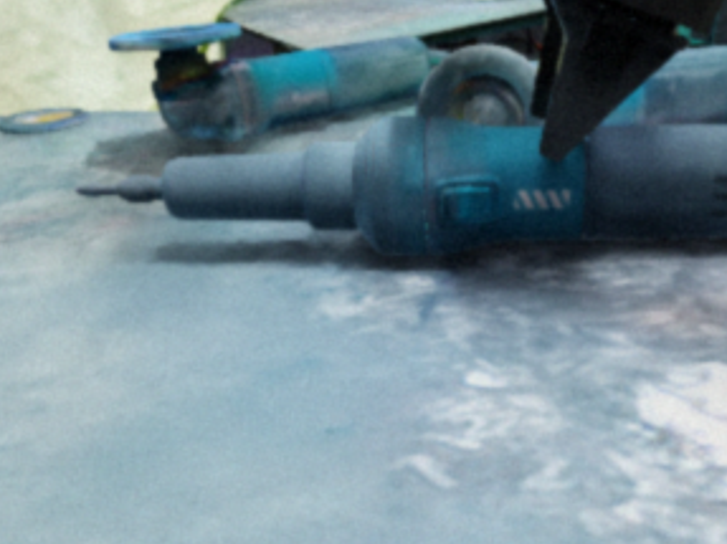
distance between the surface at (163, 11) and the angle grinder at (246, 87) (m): 0.821
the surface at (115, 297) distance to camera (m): 0.419
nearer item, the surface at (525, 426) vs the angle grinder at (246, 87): surface at (525, 426)
